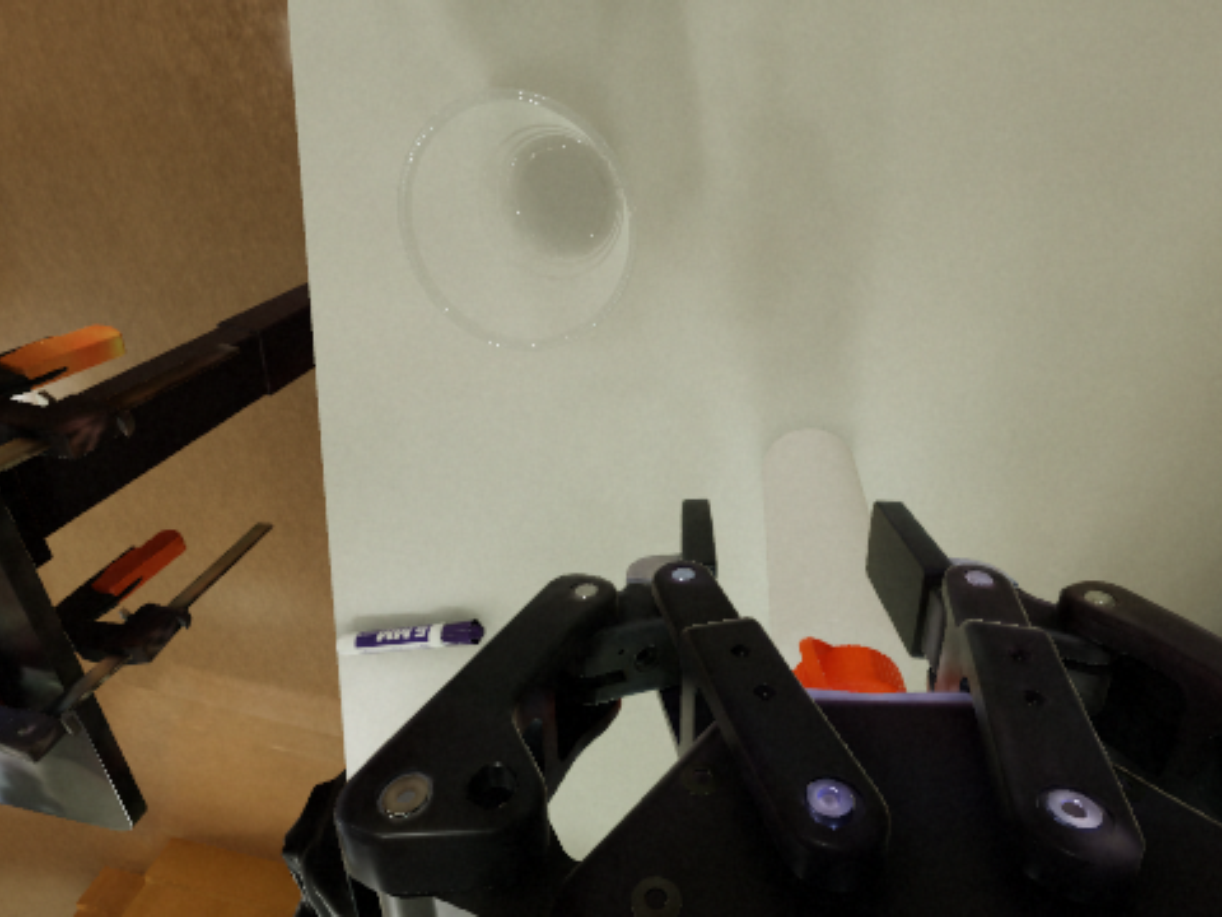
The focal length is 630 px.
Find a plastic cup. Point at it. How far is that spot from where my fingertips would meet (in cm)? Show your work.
Where the fingertips would meet: pixel (786, 532), depth: about 16.8 cm
Plastic cup: pixel (523, 233), depth: about 32.2 cm
Forward = object depth - fingertip depth = 32.2 - 16.8 = 15.4 cm
Right of the fingertips: about -10.1 cm
Down from the fingertips: about -13.4 cm
Distance = sqrt(forward^2 + right^2 + down^2) = sqrt(15.4^2 + (-10.1)^2 + (-13.4)^2) = 22.8 cm
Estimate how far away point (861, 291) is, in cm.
31.7
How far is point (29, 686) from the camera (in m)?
0.461
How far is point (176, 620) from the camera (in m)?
0.518
